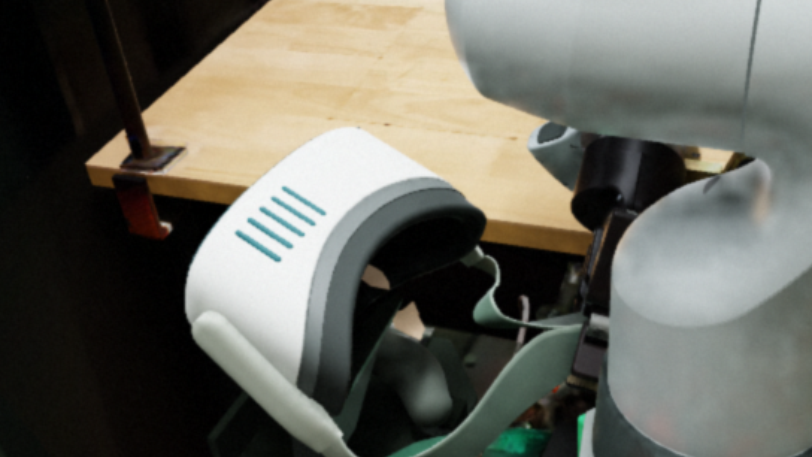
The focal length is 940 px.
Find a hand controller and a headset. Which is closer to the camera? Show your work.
Hand controller: at (393, 366), depth ≈ 69.8 cm
Headset: at (300, 250), depth ≈ 54.6 cm
Compare the depths: 54.6 < 69.8
Closer to the camera: headset
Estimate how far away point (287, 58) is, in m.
1.19
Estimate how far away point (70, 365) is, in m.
1.00
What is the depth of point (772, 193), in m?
0.36
